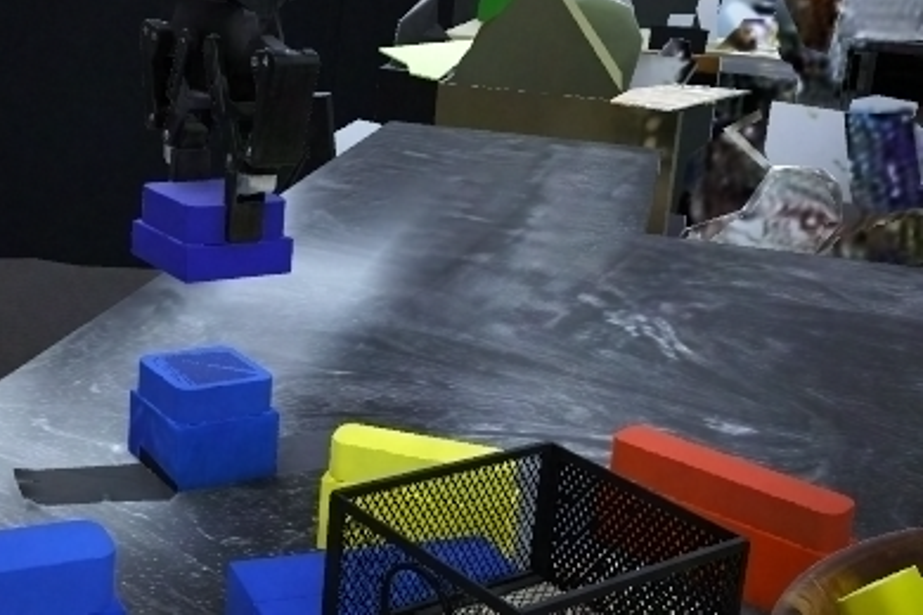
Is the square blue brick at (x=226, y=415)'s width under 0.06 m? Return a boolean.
False

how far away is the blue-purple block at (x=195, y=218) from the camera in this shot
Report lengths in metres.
0.722 m

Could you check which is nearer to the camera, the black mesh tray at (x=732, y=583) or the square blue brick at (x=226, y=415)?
The black mesh tray

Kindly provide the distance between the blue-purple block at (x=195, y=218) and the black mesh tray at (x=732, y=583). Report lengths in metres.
0.332 m

